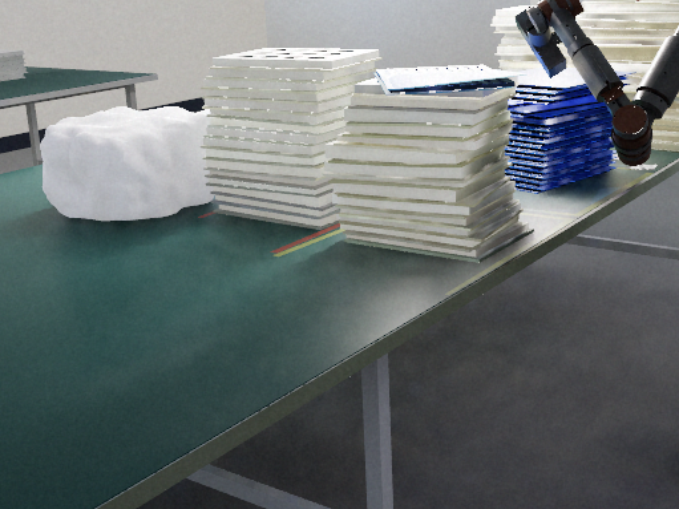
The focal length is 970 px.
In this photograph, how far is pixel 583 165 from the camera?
8.259 feet

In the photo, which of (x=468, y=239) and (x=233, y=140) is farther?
(x=233, y=140)

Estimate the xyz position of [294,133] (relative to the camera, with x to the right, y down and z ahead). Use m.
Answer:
(-0.103, -0.276, 2.205)

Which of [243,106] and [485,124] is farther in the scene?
[243,106]

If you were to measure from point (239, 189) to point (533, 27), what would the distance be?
79.3 cm

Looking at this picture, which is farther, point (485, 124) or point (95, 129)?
point (95, 129)

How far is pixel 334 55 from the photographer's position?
7.463 ft

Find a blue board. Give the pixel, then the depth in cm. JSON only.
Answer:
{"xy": [463, 77], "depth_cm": 187.2}

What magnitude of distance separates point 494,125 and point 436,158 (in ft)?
0.60

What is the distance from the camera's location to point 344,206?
6.745 ft

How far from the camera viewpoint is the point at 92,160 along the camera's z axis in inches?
90.01

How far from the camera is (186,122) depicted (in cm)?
241.4

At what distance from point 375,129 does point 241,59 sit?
43.1 centimetres

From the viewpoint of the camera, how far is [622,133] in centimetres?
179.0

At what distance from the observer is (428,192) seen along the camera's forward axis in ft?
6.38

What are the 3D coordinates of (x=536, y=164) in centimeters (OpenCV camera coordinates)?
(49.2, -22.7, 241.2)

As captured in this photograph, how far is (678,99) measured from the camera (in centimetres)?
276.8

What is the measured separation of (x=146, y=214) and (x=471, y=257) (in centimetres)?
84.0
